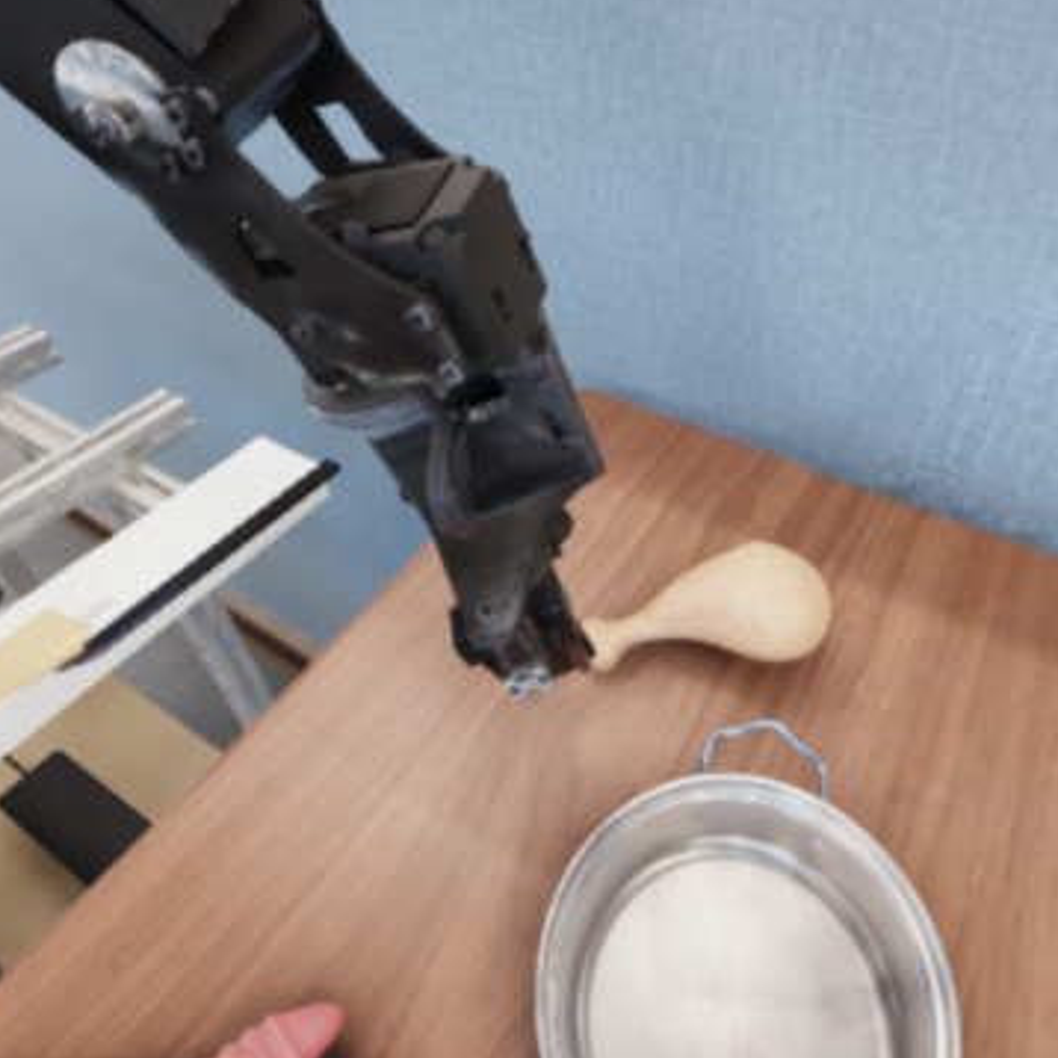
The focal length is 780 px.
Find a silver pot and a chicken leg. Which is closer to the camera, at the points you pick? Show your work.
Silver pot: at (802, 1035), depth ≈ 19.9 cm
Chicken leg: at (758, 607), depth ≈ 26.4 cm
Compare the depths: 19.9 < 26.4
Answer: silver pot
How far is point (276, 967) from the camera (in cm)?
21.2
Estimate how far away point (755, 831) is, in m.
0.23
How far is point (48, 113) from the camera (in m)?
0.12
